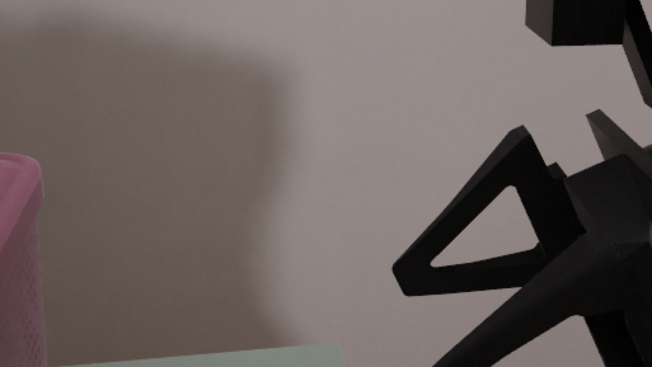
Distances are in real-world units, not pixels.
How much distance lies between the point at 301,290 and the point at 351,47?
0.341 meters

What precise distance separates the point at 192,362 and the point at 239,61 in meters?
0.464

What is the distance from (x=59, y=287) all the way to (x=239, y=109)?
1.122ft

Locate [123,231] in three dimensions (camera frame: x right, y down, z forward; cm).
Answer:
(-26.7, 6.4, 128.3)

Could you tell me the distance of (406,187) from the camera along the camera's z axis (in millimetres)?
1308

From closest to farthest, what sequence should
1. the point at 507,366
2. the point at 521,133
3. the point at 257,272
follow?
the point at 521,133
the point at 257,272
the point at 507,366

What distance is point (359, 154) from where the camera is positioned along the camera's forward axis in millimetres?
1286

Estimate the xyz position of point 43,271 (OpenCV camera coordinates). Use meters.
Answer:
(-0.374, 0.116, 1.288)

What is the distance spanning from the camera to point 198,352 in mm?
1350

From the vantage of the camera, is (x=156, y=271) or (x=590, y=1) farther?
(x=156, y=271)

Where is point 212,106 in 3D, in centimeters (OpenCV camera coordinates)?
(-14.5, -9.9, 124.4)

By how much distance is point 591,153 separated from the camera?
4.339 feet

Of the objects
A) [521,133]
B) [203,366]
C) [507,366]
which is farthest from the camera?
[507,366]

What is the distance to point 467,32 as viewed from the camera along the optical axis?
1251mm

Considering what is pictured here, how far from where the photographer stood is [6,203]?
64.4 cm

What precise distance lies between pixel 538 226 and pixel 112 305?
100.5cm

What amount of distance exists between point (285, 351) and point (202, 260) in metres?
0.424

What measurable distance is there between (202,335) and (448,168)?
408mm

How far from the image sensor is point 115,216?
4.185 ft

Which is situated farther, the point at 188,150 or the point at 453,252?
the point at 453,252

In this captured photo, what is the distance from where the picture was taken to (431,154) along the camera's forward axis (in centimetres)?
129.8

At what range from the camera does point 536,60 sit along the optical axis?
50.12 inches

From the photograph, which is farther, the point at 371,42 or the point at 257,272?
the point at 257,272
